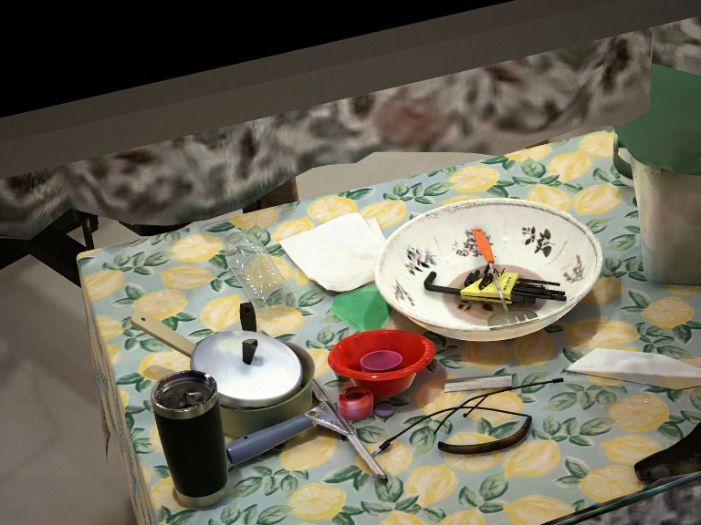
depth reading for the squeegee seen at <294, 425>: 3.1 metres
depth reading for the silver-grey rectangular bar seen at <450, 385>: 3.1 metres
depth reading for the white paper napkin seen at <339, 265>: 3.4 metres
